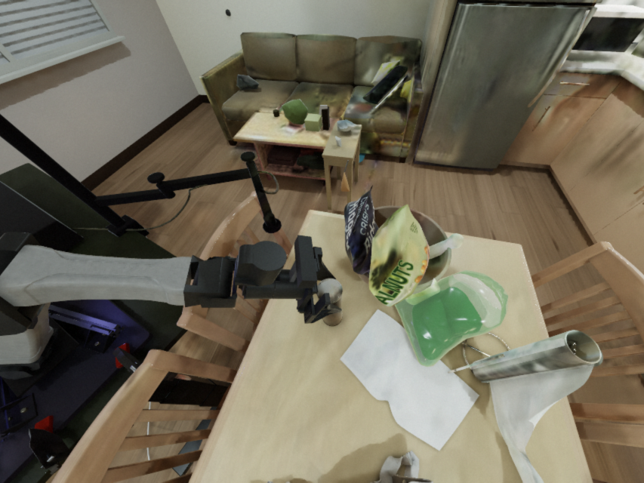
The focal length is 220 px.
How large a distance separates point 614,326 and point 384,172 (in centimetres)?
189.0

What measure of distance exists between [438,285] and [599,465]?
1321 millimetres

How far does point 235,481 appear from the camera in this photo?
17.57 inches

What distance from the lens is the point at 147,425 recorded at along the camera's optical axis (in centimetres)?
115.3

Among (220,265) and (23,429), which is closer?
(220,265)

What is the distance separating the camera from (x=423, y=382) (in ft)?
1.627

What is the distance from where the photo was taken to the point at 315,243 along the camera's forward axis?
76.6cm

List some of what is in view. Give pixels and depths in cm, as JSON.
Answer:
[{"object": "roll", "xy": [550, 361], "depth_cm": 30.1}, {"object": "green plastic bag", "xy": [466, 296], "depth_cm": 45.3}, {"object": "white paper sheet", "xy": [378, 355], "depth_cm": 53.9}]

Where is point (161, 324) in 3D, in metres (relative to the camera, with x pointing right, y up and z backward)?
(-0.392, -0.210, -0.608)

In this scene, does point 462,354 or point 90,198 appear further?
point 90,198

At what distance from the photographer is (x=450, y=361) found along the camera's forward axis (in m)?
0.516

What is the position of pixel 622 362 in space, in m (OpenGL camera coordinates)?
(1.635, -0.654, -1.042)

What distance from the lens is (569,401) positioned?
38.73 inches

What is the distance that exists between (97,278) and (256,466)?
17.61 inches

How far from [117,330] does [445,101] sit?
2222 mm

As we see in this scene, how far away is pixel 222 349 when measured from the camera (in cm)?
131.9

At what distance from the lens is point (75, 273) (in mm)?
322

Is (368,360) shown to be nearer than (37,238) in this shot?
Yes
